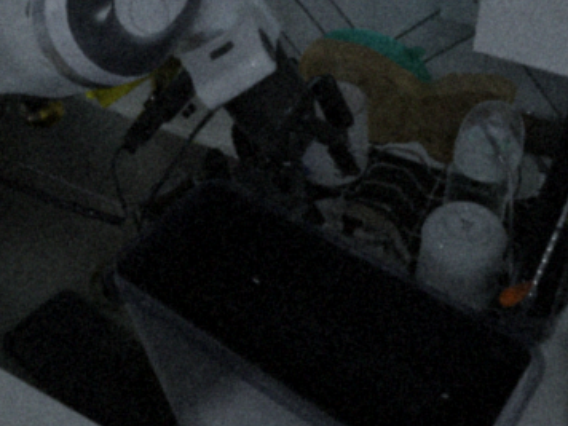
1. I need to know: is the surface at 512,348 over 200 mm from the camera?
yes
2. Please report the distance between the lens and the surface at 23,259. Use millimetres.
about 1190 mm
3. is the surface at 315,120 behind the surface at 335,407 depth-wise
yes
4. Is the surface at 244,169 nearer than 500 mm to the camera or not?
no
